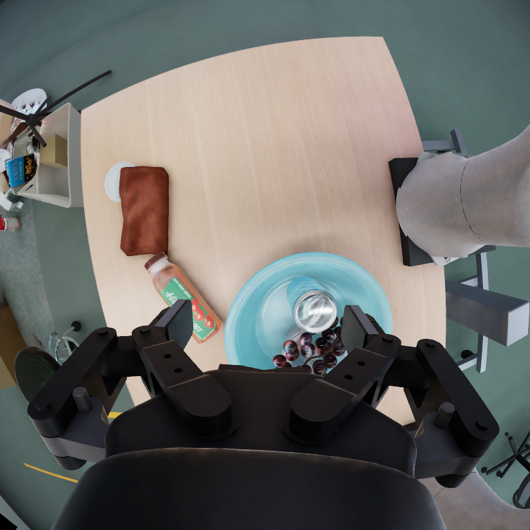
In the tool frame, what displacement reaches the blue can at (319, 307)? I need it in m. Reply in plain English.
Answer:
The hand-frame displacement from the fingertips to the blue can at (319, 307) is 0.056 m right, 0.057 m down and 0.143 m forward.
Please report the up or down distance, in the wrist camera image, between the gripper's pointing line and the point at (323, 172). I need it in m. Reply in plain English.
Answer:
0.105 m up relative to the gripper axis.
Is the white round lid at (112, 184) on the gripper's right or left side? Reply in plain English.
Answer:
Looks like left.
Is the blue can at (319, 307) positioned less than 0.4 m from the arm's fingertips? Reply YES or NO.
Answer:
YES
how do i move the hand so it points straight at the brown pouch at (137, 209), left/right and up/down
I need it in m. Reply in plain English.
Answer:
The move is 0.211 m left and 0.053 m up.
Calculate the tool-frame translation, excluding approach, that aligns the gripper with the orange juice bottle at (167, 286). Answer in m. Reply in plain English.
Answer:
The in-plane displacement from the gripper axis to the orange juice bottle at (167, 286) amounts to 0.148 m left and 0.056 m down.
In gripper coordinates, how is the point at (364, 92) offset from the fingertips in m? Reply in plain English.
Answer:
You'd move 0.159 m right, 0.258 m up and 0.307 m forward.
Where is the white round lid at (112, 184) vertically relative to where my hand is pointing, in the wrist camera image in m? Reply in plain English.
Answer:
0.099 m up relative to the gripper axis.
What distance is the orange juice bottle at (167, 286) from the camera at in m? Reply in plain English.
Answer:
Maybe 0.374 m.
